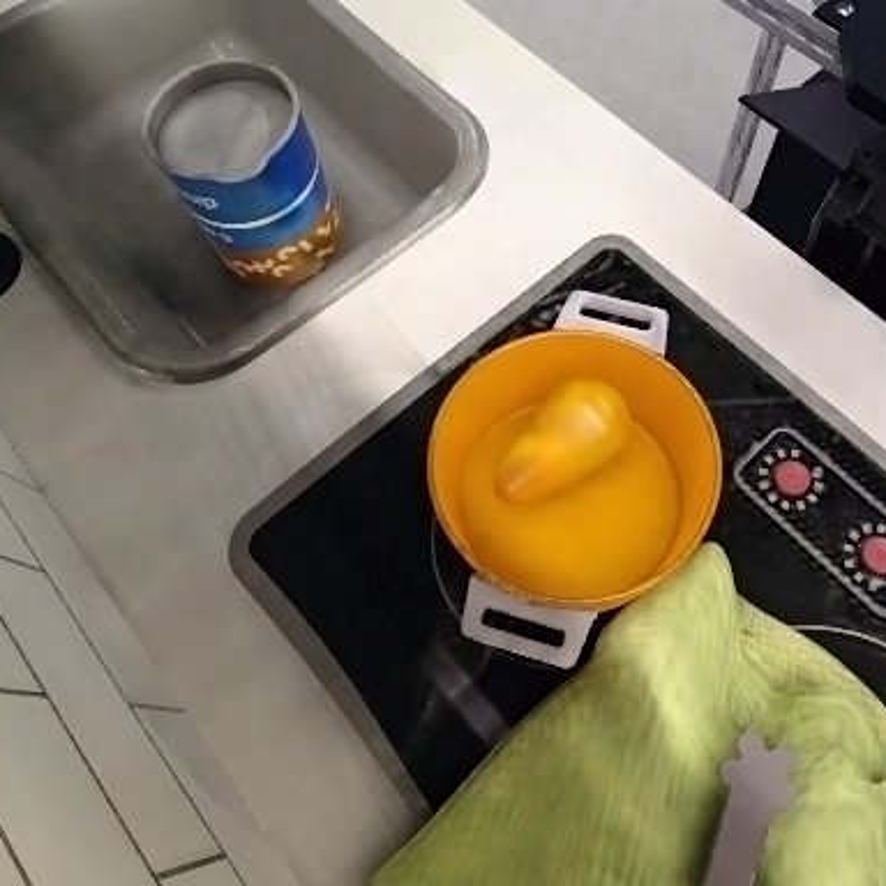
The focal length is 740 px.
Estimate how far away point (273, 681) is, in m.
0.241
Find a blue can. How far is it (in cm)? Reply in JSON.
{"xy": [273, 231], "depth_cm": 33.2}
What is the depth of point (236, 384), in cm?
28.3
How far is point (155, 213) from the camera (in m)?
0.390
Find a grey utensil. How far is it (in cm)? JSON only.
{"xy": [744, 841], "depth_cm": 19.5}
